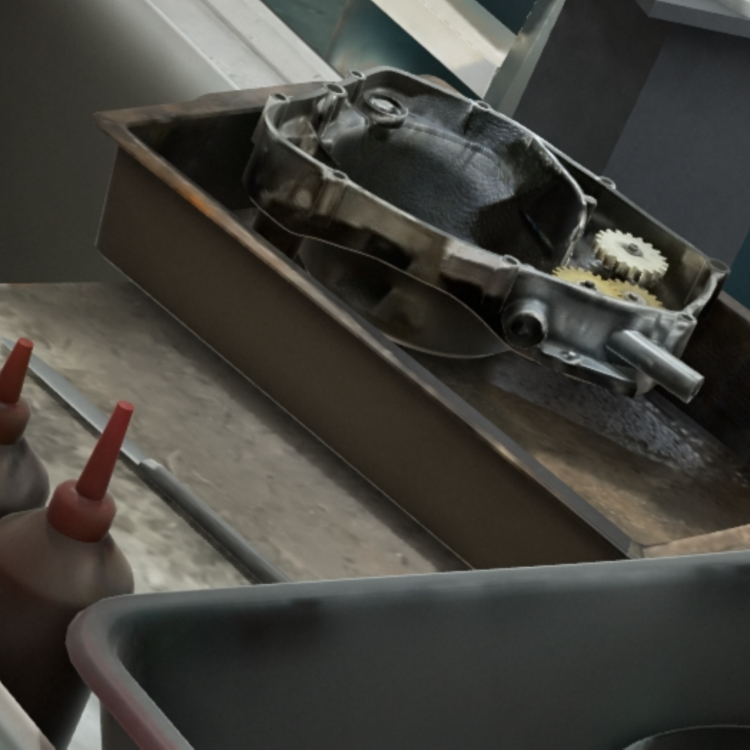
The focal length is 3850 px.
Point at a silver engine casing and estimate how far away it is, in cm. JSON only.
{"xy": [504, 242], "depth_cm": 209.6}
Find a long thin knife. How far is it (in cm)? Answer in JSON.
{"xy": [261, 564], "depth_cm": 175.6}
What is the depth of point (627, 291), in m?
1.996
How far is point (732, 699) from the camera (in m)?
1.688
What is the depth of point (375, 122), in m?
2.060
